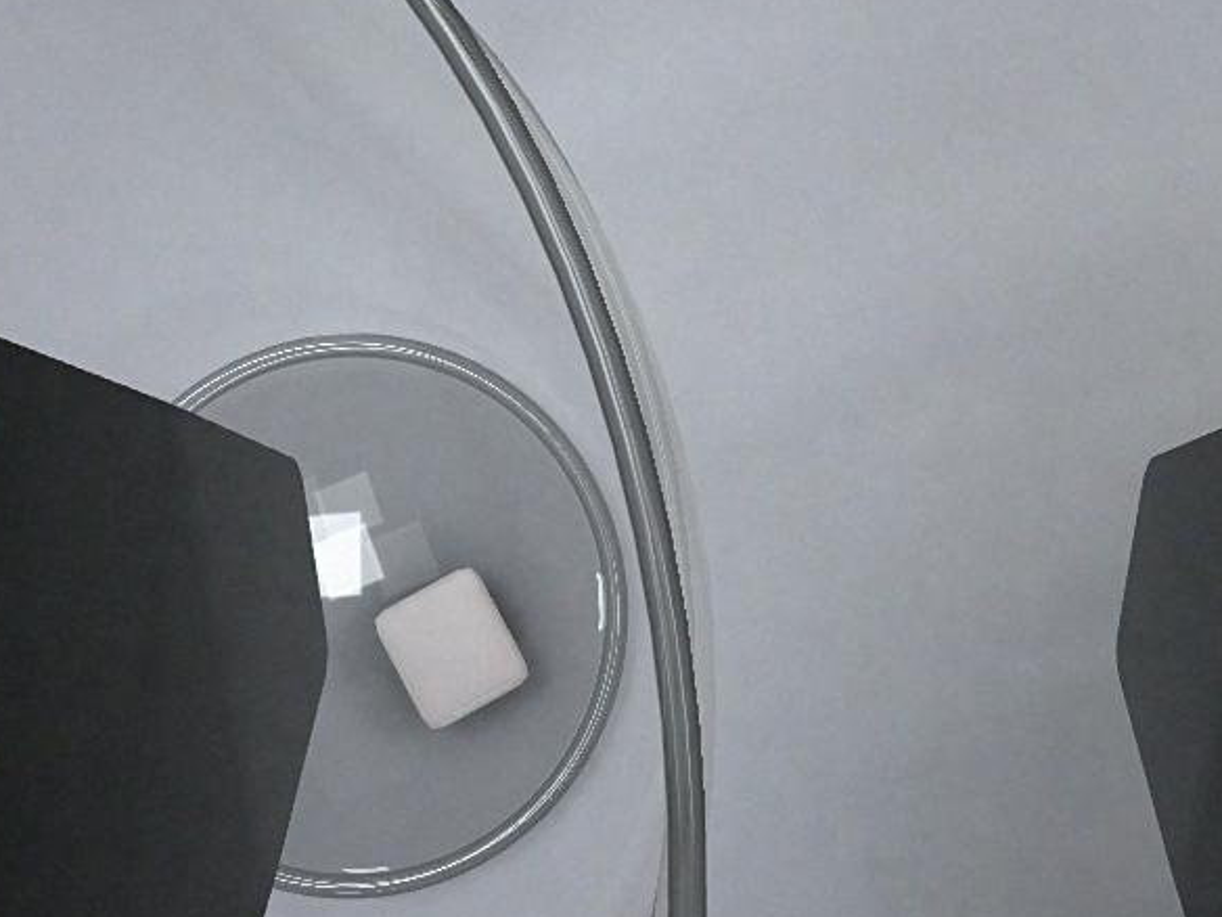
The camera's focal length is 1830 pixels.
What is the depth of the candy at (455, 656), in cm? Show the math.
Physical size ≈ 1.4 cm
Edges: (420, 590), (482, 705)
Size in pixels = sqrt((482 - 420)^2 + (705 - 590)^2) = 131 px
Distance = focal length * physical size / size in pixels = 1830 * 1.4 / 131 = 19.6 cm
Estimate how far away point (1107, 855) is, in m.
0.207
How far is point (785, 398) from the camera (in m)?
0.213
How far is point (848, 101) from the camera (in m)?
0.217
